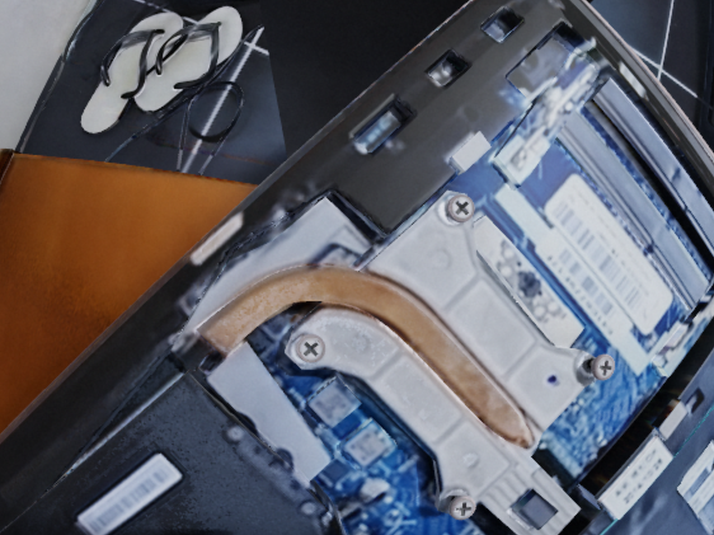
Query: Could you estimate how far the white flip flop seen at (128, 52) is from the camera? Report lengths in millimetres. Format: JSON
Result: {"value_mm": 883}
Query: Estimate the camera's range to the spot at pixel (320, 93). Report lengths in millimetres. Format: JSON
Result: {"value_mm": 372}
Query: What's the camera depth reading for the spot at pixel (571, 61)? Report lengths in millimetres. Format: JSON
Result: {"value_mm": 119}
Query: What distance is the spot at pixel (573, 253) from the camera at? Report lengths in millimetres. Format: JSON
Result: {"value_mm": 122}
Query: More than 56 mm between the camera and the spot at pixel (492, 212)? Format: JSON
Result: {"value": true}
Query: what is distance between the spot at pixel (320, 93) and the white flip flop seen at (128, 52)
Report lengths in millimetres. Format: JSON
Result: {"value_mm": 726}
Query: How distant is the spot at pixel (492, 212) from the spot at pixel (573, 253)? Report lengths in millimetres. Format: JSON
Result: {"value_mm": 25}
Query: How far is the spot at pixel (713, 291) from me, looking through this camera? Report lengths in millimetres. Format: JSON
Result: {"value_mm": 125}
